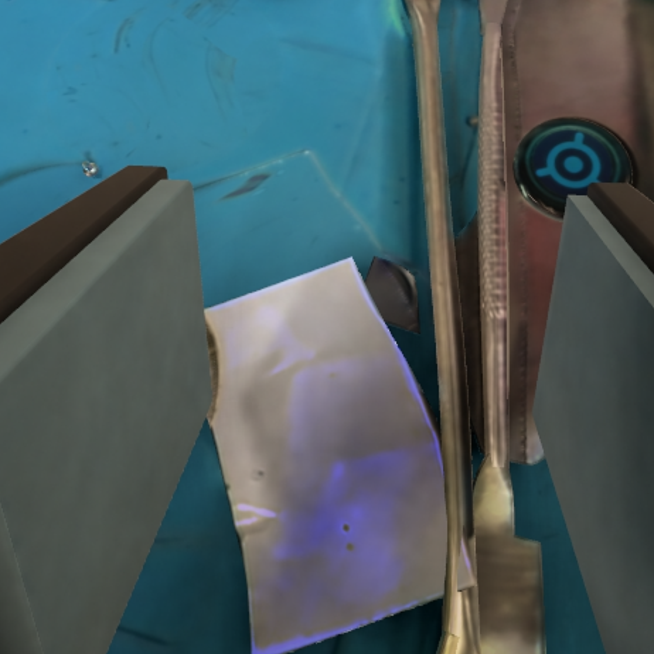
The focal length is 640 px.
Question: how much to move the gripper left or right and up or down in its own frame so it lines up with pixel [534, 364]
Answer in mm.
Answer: Aligning the claw with pixel [534, 364] in the gripper's own frame takes 23 millimetres right and 18 millimetres down.

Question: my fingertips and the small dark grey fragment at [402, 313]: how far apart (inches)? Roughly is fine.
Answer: Roughly 1 inch.

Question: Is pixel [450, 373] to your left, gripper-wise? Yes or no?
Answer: No.

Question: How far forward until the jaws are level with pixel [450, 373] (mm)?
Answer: Roughly 11 millimetres.

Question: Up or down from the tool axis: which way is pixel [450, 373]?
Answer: In gripper coordinates, the vertical direction toward pixel [450, 373] is down.

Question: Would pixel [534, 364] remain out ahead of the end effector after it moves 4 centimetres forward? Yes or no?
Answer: No.

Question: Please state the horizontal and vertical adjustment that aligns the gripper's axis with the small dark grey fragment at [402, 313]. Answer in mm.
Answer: Move the gripper 4 millimetres right and 13 millimetres down.

